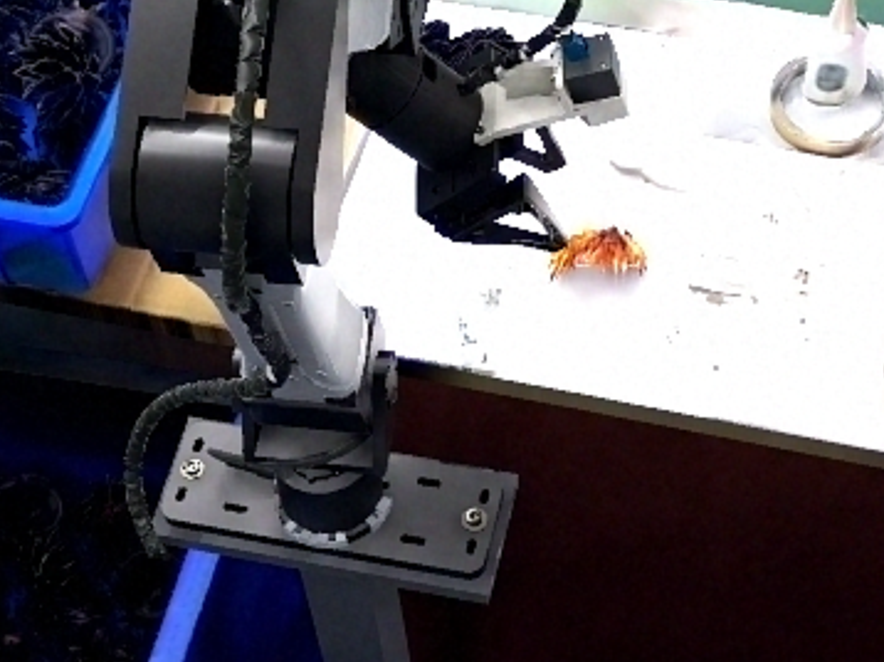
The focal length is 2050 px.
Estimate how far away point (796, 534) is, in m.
2.090
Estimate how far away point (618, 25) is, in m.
1.460
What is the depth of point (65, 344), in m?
2.223
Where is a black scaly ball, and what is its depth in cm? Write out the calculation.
Position in the image: (70, 65)
Edge pixels: (45, 27), (69, 120)
Apparent size = √((69 − 45)² + (120 − 27)²) = 96 px
Real size ≈ 6.0 cm
Depth = focal length × real size / apparent size = 2050 × 6.0 / 96 = 128.1 cm
